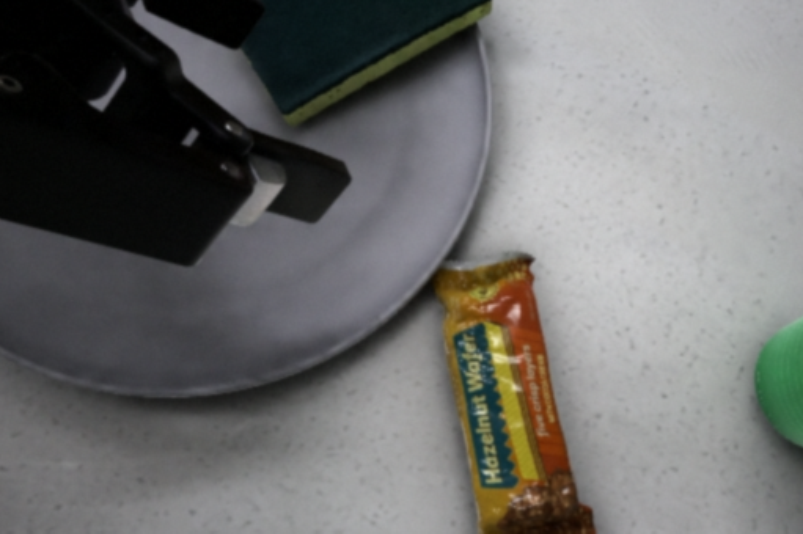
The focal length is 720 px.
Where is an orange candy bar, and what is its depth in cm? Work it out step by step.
Position in the image: (514, 437)
Endpoints: (457, 408), (553, 391)
Apparent span = √((553 - 457)² + (408 - 391)²) = 97 px
Actual span ≈ 3.9 cm
Depth = focal length × actual span / apparent span = 720 × 3.9 / 97 = 28.9 cm
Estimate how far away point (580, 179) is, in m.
0.346
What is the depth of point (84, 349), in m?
0.290
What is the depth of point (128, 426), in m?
0.293
